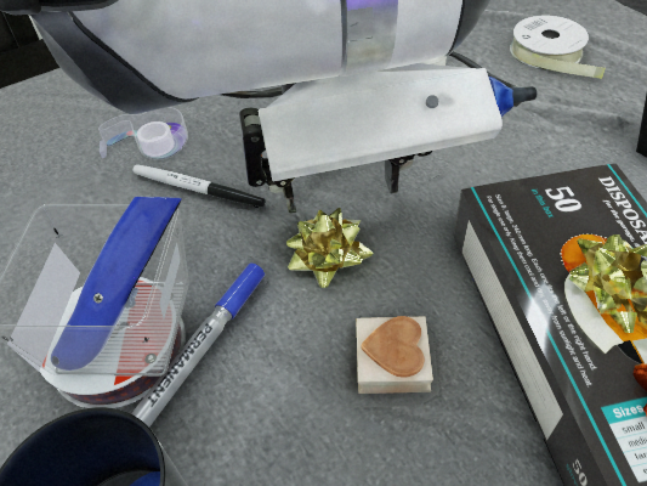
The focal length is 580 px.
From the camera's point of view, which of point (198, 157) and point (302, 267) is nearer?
point (302, 267)

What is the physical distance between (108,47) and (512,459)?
32.9 centimetres

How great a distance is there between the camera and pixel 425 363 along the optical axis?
395 millimetres

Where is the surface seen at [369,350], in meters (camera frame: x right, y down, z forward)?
(0.032, 0.074, 0.400)

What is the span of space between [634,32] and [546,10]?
108 mm

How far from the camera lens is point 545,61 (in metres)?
0.632

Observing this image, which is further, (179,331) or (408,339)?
(179,331)

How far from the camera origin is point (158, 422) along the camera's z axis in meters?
0.401

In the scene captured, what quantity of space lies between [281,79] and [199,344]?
24.5cm

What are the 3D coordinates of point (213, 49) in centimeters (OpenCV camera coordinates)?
(-3.9, -6.9, 20.7)

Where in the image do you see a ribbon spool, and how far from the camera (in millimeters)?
(551,40), 642 millimeters

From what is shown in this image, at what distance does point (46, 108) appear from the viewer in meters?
0.649

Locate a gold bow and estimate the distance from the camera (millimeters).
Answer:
(324,256), 477 millimeters

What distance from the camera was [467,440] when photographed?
377mm

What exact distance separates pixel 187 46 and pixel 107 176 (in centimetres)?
40.1

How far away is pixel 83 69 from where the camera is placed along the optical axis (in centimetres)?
19.9

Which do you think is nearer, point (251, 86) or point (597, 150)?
point (251, 86)

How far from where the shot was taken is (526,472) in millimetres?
363

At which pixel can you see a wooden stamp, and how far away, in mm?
(407, 362), 392 mm

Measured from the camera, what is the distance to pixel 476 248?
440mm
